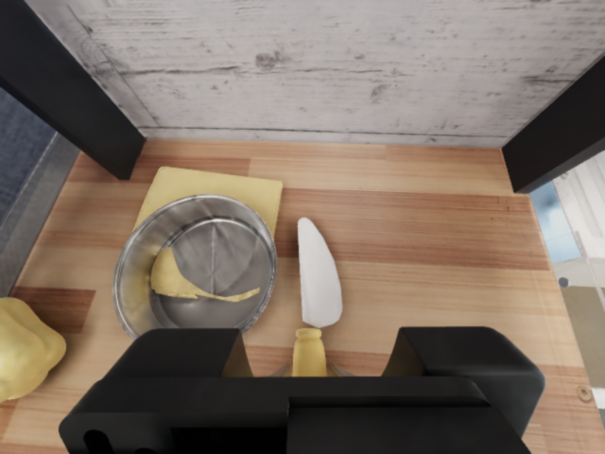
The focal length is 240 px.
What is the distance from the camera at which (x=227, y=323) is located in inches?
6.37

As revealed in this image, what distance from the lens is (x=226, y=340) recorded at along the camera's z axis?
0.145 feet

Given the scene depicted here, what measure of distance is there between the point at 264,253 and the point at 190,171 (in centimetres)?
9.7

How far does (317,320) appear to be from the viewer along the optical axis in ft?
0.487

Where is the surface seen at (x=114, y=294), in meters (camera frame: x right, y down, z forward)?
(-0.111, 0.040, 0.142)

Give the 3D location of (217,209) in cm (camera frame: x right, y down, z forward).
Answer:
(-6.2, -1.3, 17.7)

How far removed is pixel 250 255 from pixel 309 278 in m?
0.049

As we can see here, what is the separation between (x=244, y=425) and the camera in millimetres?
32

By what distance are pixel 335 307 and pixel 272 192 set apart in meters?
0.101

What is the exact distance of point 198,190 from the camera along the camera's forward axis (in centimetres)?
19.8

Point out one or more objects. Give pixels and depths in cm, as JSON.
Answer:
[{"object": "knife", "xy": [320, 273], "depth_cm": 16.1}, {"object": "silver metal pan", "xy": [218, 246], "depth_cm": 18.1}]

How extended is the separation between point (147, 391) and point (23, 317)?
197 mm

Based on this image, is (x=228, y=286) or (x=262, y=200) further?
(x=262, y=200)

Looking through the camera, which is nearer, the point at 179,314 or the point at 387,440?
the point at 387,440

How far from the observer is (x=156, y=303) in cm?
16.7

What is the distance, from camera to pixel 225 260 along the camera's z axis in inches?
6.97

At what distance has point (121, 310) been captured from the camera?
0.458 feet
